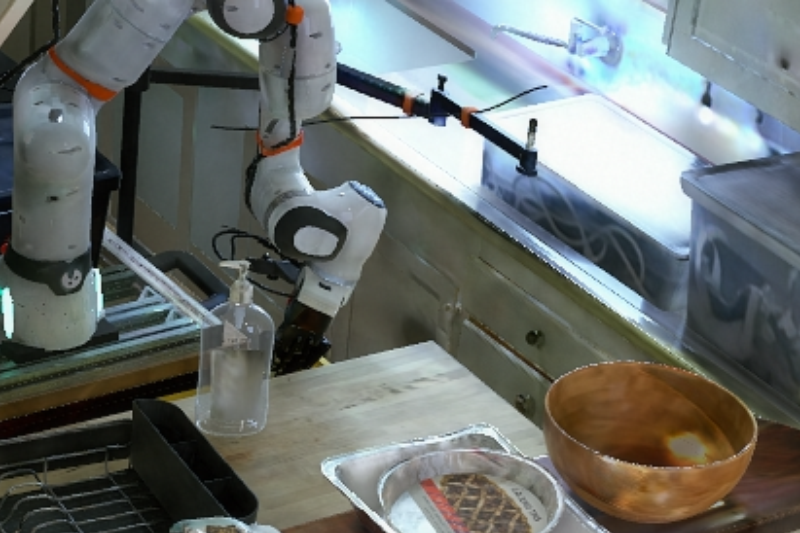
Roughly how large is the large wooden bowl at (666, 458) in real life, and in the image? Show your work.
Physical size ≈ 27.8 cm
Edge pixels: (545, 442), (755, 442)
Size in the image = 755 − 545 = 210 px
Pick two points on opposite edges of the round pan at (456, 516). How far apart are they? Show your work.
Physical size ≈ 22.0 cm
Edge pixels: (385, 513), (562, 513)
Size in the image = 562 − 385 = 177 px
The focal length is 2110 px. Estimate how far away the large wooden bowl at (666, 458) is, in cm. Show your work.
Distance from the camera = focal length × physical size / size in the image = 2110 × 27.8 / 210 = 279.3 cm
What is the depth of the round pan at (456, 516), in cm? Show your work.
Distance from the camera = focal length × physical size / size in the image = 2110 × 22.0 / 177 = 262.3 cm
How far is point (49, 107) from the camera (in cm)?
286.0
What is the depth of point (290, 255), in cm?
311.9
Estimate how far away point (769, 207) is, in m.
3.33
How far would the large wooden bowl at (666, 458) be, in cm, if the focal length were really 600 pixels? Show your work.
Distance from the camera = focal length × physical size / size in the image = 600 × 27.8 / 210 = 79.4 cm
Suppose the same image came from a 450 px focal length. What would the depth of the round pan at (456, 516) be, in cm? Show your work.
Distance from the camera = focal length × physical size / size in the image = 450 × 22.0 / 177 = 55.9 cm
